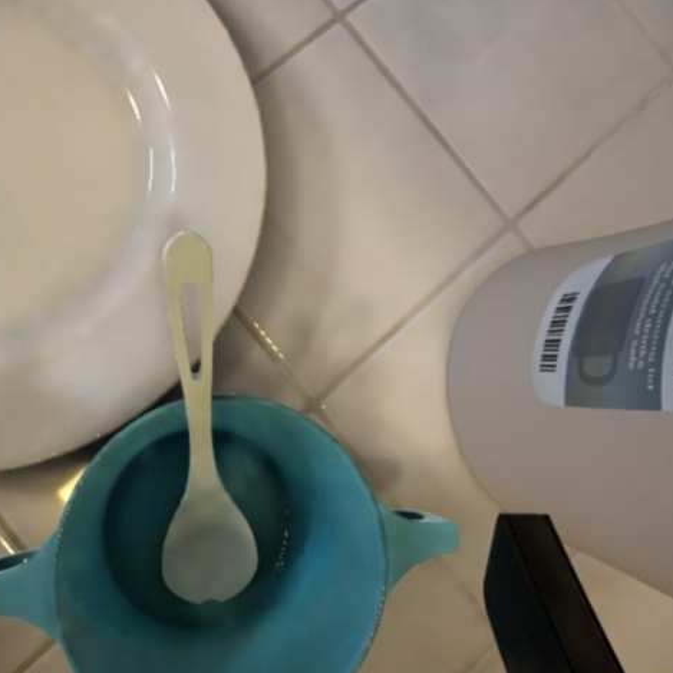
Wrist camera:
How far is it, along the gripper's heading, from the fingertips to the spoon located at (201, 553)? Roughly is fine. 9 cm
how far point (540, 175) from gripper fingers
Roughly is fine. 24 cm
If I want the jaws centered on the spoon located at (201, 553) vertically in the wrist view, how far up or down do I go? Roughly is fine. down: 11 cm
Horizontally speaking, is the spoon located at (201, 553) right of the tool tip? no
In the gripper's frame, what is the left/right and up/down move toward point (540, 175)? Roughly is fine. right: 13 cm / down: 2 cm
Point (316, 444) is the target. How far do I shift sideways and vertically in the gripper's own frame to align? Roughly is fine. right: 3 cm / down: 6 cm
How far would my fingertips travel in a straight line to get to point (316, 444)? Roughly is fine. 11 cm
